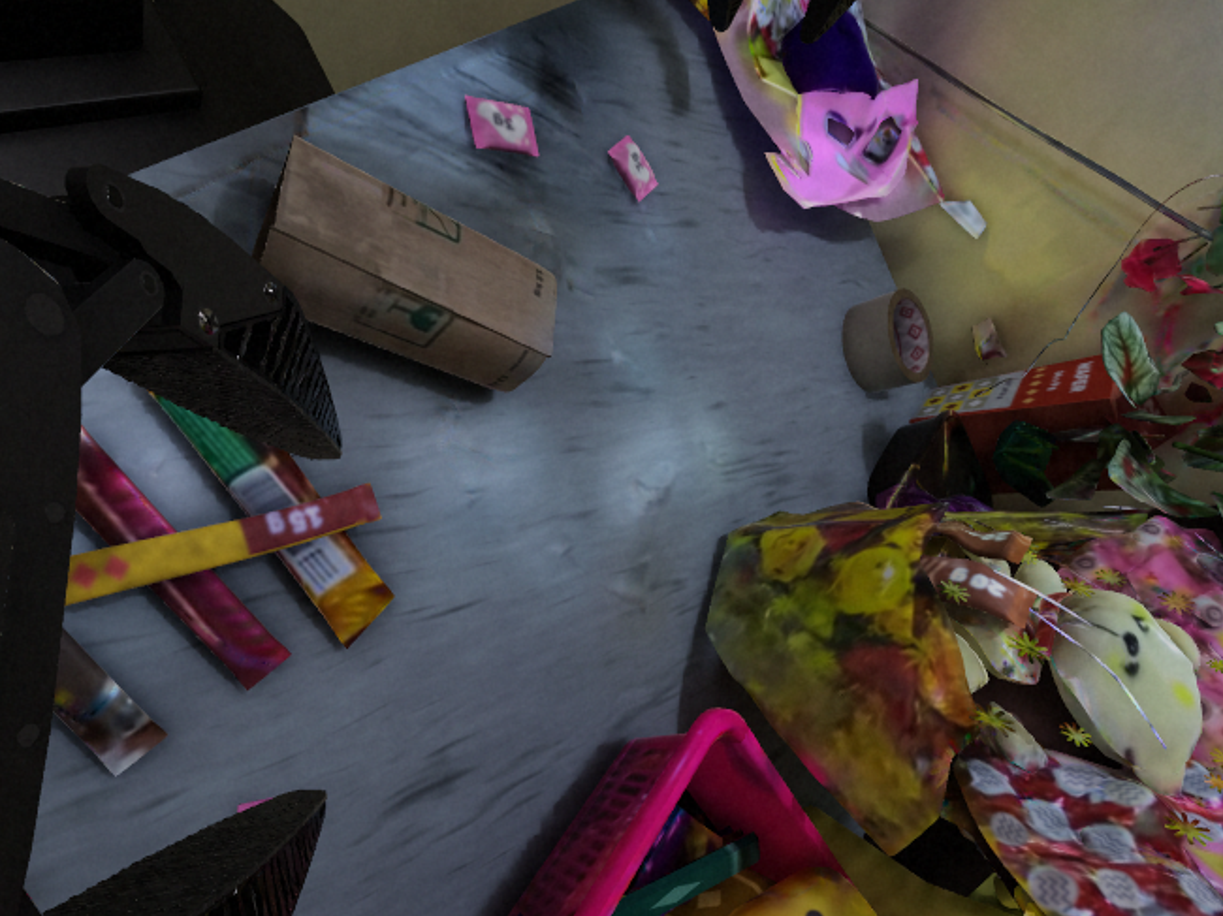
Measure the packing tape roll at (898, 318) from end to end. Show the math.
Real size ~ 9.0 cm
Opposite edges: (873, 299), (903, 387)
Size in pixels = sqrt((903 - 873)**2 + (387 - 299)**2) = 93 px
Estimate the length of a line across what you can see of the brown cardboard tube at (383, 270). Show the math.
Real size ~ 15.4 cm
Opposite edges: (267, 209), (546, 357)
Size in pixels = sqrt((546 - 267)**2 + (357 - 209)**2) = 316 px
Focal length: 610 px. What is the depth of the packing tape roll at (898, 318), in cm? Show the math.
Distance from the camera = focal length * real size / size in pixels = 610 * 9.0 / 93 = 59.0 cm
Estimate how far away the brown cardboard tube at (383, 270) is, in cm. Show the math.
Distance from the camera = focal length * real size / size in pixels = 610 * 15.4 / 316 = 29.7 cm
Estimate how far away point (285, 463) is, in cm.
28.7
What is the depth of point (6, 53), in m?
0.560
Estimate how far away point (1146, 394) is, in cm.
46.4
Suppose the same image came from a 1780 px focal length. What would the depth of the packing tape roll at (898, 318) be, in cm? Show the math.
Distance from the camera = focal length * real size / size in pixels = 1780 * 9.0 / 93 = 172.3 cm
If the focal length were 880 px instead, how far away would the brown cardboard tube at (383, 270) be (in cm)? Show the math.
Distance from the camera = focal length * real size / size in pixels = 880 * 15.4 / 316 = 42.9 cm
